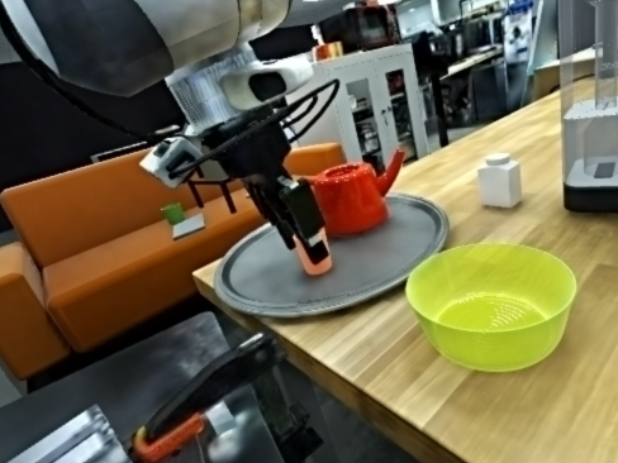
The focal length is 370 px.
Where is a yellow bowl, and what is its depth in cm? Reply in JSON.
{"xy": [523, 319], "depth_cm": 29.7}
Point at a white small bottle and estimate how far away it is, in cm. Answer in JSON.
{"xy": [502, 179], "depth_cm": 49.2}
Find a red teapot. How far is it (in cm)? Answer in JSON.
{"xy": [356, 184], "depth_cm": 51.3}
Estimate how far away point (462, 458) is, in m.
0.21
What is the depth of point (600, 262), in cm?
34.6
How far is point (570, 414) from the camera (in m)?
0.22
